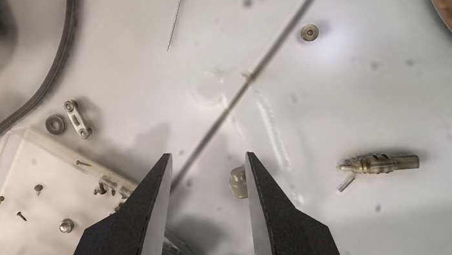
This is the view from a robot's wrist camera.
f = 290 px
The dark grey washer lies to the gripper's left.
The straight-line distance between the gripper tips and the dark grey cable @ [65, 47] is 10.8 cm.
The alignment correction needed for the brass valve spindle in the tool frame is 7.5 cm to the right and 3.3 cm down.
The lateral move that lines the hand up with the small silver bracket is 7.5 cm to the left.
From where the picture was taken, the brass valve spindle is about 13.8 cm away.
